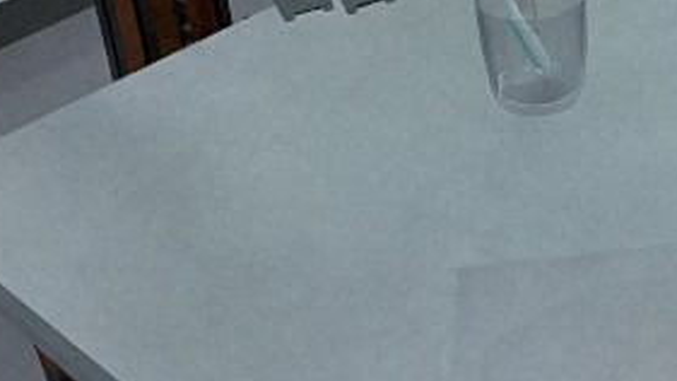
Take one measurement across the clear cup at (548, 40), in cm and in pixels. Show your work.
Actual span ≈ 7.5 cm
Endpoints: (482, 46), (587, 38)
Span in pixels = sqrt((587 - 482)^2 + (46 - 38)^2) = 105 px
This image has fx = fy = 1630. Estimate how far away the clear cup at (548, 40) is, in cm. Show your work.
Depth = focal length * actual span / span in pixels = 1630 * 7.5 / 105 = 116.4 cm
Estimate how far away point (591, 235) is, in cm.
104.3
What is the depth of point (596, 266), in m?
1.013
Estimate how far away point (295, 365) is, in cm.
96.5
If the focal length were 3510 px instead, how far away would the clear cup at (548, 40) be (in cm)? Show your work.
Depth = focal length * actual span / span in pixels = 3510 * 7.5 / 105 = 250.7 cm
